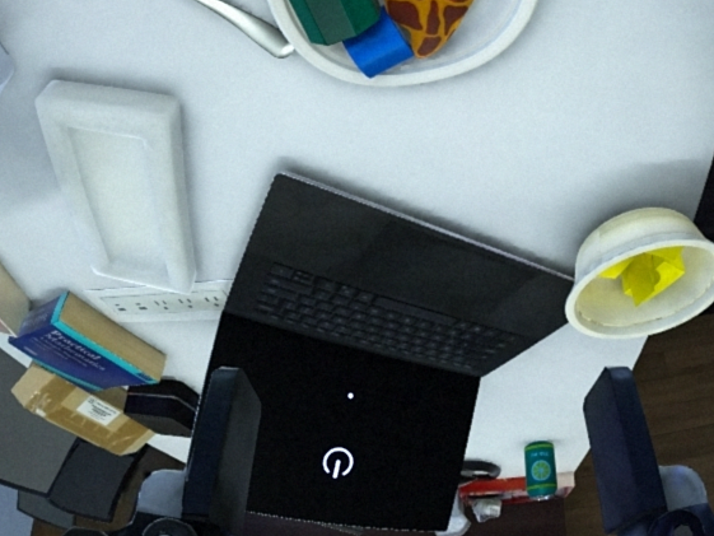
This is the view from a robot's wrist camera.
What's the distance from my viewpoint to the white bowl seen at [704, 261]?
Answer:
35.2 centimeters.
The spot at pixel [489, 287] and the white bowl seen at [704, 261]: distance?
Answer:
20.8 centimeters.
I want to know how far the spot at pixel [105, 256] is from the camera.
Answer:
43.6 centimeters.
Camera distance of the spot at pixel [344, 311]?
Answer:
49.2 centimeters.
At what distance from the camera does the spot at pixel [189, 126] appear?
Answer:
33.1 centimeters.
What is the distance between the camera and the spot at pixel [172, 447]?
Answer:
124.3 centimeters.
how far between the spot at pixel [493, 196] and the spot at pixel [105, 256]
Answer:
37.1 centimeters.
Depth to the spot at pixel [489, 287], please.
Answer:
43.9 centimeters.
